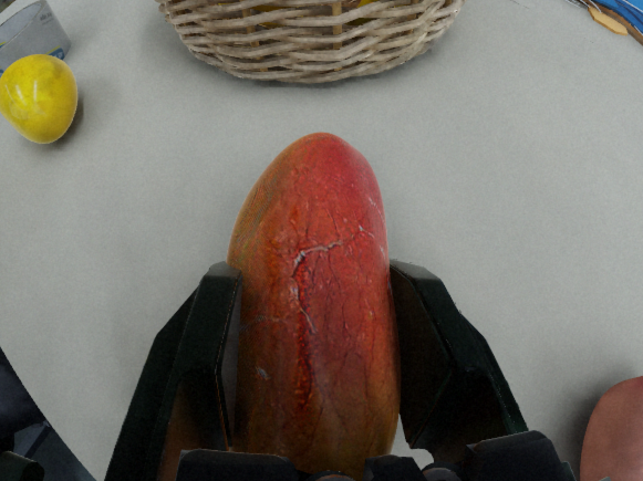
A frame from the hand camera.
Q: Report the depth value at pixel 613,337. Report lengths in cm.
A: Approximately 11.5 cm.
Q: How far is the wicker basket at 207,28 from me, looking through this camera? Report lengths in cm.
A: Approximately 14.8 cm.
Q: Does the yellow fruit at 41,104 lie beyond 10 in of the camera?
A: No.
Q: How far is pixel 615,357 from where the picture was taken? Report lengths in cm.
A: Approximately 11.1 cm.
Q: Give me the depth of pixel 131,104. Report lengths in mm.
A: Approximately 179 mm.
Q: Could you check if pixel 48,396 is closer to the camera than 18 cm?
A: Yes.
